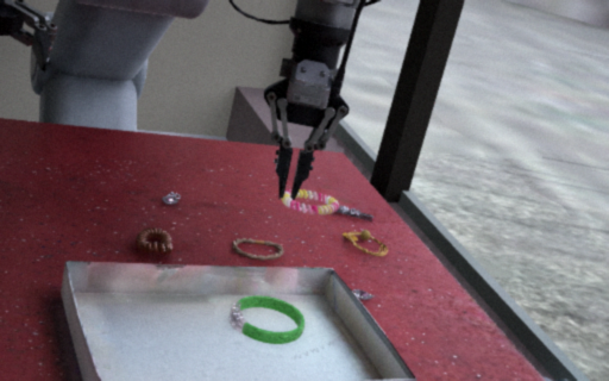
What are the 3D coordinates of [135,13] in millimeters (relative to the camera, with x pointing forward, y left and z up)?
(1417, 258, 269)

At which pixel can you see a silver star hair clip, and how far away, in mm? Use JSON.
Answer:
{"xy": [350, 212], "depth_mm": 1274}

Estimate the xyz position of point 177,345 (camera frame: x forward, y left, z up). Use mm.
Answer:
(886, 121, -148)

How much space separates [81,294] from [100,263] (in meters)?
0.04

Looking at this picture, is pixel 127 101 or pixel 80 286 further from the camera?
pixel 127 101

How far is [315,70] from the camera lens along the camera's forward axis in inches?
37.35

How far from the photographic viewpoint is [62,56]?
159.9 cm

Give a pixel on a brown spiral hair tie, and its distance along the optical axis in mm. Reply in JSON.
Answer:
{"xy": [165, 248], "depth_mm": 1061}

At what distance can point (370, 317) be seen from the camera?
951 mm

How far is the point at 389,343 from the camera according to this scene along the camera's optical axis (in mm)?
911

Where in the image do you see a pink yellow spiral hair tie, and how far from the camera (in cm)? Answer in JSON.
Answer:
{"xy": [328, 210], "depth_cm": 101.9}

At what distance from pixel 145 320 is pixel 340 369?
0.647 ft

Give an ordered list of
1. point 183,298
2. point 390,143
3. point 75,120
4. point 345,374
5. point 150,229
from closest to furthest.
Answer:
point 345,374
point 183,298
point 150,229
point 75,120
point 390,143

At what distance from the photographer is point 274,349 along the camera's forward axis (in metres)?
0.92

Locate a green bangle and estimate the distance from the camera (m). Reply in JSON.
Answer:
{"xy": [240, 326], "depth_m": 0.925}

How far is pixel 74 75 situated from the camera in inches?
65.36

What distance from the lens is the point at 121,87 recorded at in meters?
1.70

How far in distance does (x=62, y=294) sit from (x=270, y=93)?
0.973 ft

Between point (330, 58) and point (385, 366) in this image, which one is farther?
point (330, 58)

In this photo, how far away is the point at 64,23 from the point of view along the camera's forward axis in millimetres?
1506

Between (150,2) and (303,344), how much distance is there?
637 mm
